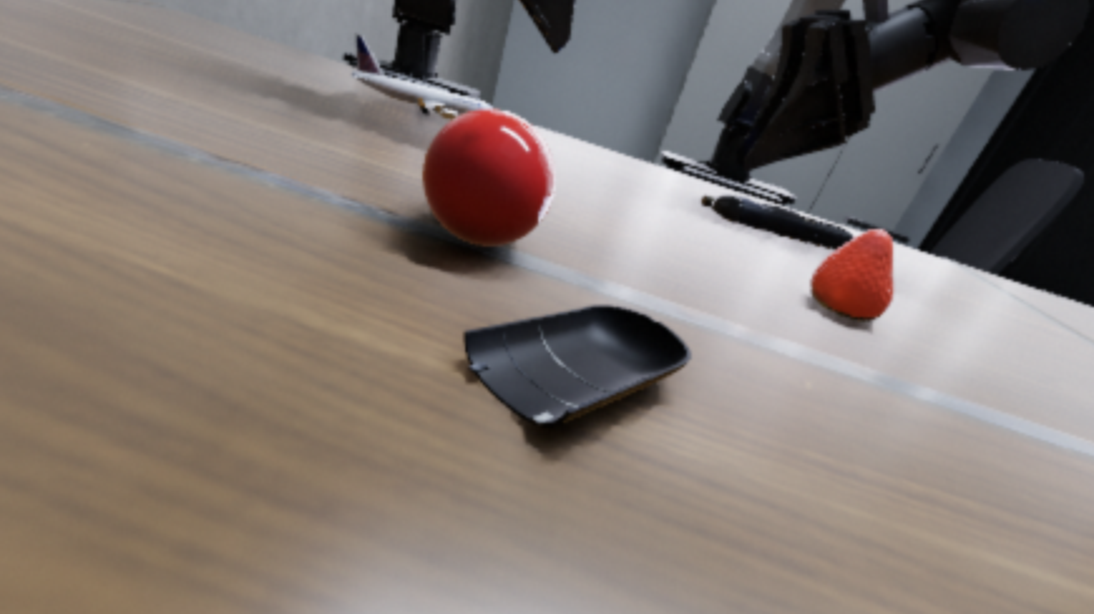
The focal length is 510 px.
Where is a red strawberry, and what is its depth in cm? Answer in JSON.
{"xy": [866, 262], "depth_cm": 27.6}
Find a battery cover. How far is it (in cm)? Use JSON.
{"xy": [614, 366], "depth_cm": 16.7}
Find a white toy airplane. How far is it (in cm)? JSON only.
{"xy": [401, 89], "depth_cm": 48.1}
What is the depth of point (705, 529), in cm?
11.7
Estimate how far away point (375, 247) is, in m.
0.200
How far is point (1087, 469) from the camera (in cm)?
20.4
